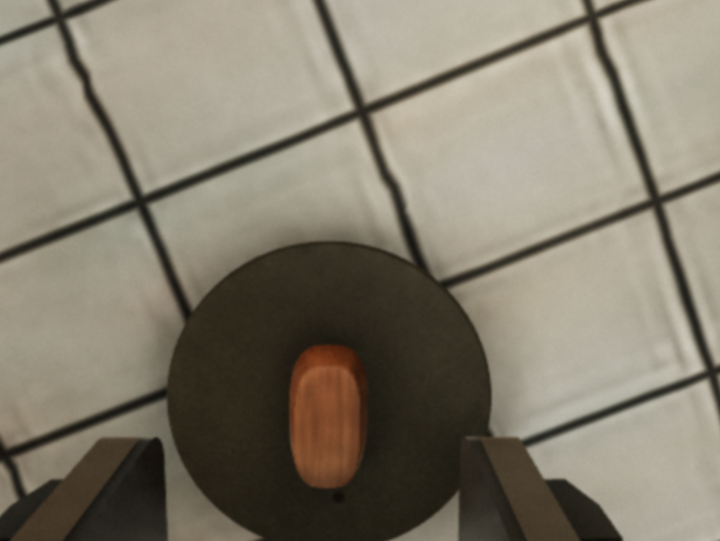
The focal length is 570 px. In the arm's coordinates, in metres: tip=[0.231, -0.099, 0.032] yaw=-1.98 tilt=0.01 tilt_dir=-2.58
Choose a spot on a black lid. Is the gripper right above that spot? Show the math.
Black lid: pixel (306, 425)
Going straight down, the gripper lands at: (319, 428)
Gap right in the image ≈ -0.003 m
Gap up in the image ≈ 0.001 m
Image right, in the arm's axes = (cos(yaw), sin(yaw)) = (cos(-1.98), sin(-1.98)) = (-0.398, -0.917)
Image up, in the arm's axes = (-sin(yaw), cos(yaw)) = (0.917, -0.398)
Move = gap right × image right + gap up × image up = -0.003 × (-0.398, -0.917) + 0.001 × (0.917, -0.398) = (0.002, 0.002) m
Target = tip + move = (0.231, -0.099) + (0.002, 0.002) = (0.233, -0.097) m
Distance to move = √(0.002² + 0.002²) = 0.003 m
Lined up (within 0.02 m)? 0.003 < 0.02, so yes
